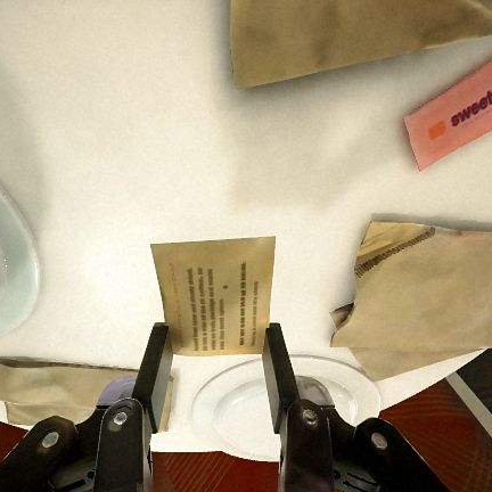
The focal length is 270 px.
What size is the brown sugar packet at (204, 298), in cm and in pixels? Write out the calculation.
Real size ≈ 4.5 cm
Edges: (161, 301), (270, 294)
Size in pixels = √((270 − 161)² + (301 − 294)²) = 109 px
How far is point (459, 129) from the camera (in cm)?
13.6
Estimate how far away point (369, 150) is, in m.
0.146
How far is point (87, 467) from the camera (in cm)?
7.6
